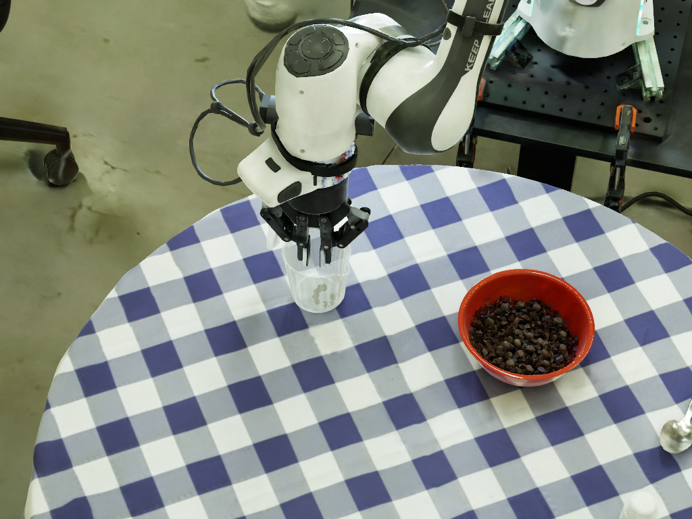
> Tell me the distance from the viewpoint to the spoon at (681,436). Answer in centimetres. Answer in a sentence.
It's 207 cm away.
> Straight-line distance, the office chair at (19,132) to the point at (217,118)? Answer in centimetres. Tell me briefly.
Somewhere around 40 cm.
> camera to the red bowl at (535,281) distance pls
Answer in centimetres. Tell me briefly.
Roughly 215 cm.
